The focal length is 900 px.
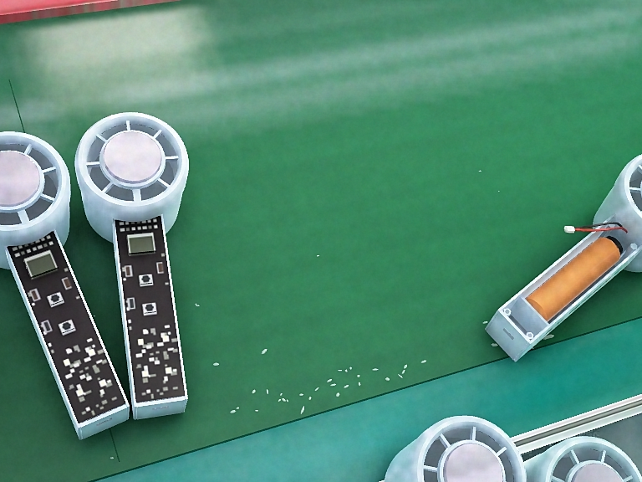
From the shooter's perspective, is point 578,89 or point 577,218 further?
point 578,89

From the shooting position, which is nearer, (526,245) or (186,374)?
(186,374)

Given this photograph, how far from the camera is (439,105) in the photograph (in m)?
0.604

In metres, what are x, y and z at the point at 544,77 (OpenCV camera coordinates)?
(0.158, -0.115, 0.633)

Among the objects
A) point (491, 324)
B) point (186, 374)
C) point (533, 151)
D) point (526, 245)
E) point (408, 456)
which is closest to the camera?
point (408, 456)

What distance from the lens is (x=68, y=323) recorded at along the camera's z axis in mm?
447

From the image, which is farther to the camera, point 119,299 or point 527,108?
point 527,108

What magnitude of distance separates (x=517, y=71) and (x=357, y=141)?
13.8 centimetres

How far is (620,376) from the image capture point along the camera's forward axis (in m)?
0.529

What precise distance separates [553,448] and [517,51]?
1.032ft

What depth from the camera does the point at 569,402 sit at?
51.5 cm

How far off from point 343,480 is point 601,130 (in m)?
0.308

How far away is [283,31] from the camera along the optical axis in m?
0.611

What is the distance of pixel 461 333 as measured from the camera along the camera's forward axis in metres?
0.525

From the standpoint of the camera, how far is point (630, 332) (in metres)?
0.544

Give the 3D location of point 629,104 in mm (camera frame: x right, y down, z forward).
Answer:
(219, -97, 635)

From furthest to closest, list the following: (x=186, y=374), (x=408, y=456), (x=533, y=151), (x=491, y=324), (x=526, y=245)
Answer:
1. (x=533, y=151)
2. (x=526, y=245)
3. (x=491, y=324)
4. (x=186, y=374)
5. (x=408, y=456)

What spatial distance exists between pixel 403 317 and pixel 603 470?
0.144 metres

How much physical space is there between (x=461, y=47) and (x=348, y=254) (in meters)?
0.192

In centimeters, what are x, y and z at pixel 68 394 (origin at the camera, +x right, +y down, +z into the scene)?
(-12.1, 7.3, 43.5)

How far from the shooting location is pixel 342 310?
1.704 feet

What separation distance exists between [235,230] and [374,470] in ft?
0.523

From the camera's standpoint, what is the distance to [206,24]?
60.2 cm
